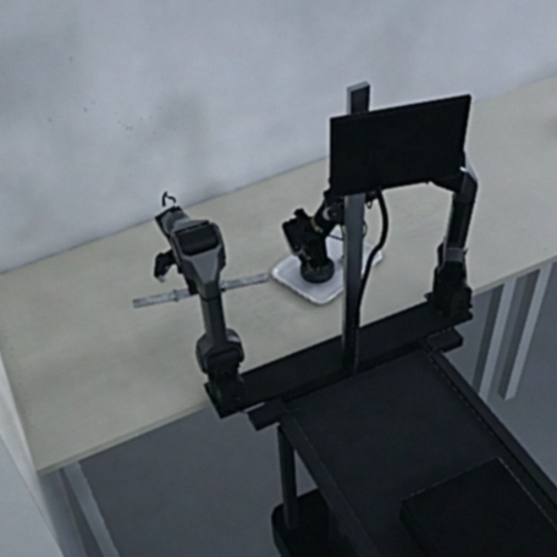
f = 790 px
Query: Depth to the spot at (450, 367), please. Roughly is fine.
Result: 187 centimeters
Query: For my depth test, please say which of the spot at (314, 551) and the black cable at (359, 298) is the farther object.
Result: the spot at (314, 551)
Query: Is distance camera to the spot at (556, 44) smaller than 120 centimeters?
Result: nope
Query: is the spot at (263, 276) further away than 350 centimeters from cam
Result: nope
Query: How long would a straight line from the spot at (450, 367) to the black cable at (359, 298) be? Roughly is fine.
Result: 35 centimeters
